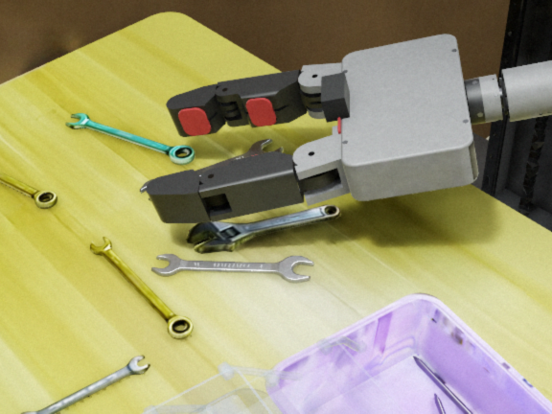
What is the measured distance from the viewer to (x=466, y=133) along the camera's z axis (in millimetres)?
741

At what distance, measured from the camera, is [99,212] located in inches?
35.57

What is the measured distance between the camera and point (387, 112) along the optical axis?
790mm

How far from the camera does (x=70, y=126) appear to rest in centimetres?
100.5

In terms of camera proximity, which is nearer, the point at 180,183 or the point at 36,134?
the point at 180,183

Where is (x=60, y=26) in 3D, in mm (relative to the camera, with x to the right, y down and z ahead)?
(-280, -235, 1127)

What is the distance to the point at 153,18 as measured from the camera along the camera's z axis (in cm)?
117.9

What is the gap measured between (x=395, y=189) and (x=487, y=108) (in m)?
0.11

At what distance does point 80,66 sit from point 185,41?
140 mm

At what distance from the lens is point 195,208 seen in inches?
31.52

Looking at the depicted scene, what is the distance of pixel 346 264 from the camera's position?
833 millimetres

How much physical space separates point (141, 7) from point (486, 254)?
62.4 centimetres

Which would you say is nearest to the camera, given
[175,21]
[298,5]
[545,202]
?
[175,21]

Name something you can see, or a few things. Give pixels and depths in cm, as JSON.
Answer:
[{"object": "silver adjustable wrench", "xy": [233, 240], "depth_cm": 85.0}, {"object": "gold ratcheting wrench", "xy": [172, 322], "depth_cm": 78.0}, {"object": "green ratcheting wrench", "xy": [176, 159], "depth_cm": 94.6}, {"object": "small silver open-end wrench", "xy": [57, 406], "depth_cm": 72.4}]

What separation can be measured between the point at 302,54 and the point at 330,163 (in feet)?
2.48

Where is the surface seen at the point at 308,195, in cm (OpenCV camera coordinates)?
(2.9, -1.0, 79.0)

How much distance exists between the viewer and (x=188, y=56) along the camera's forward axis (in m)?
1.11

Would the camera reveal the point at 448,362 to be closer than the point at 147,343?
Yes
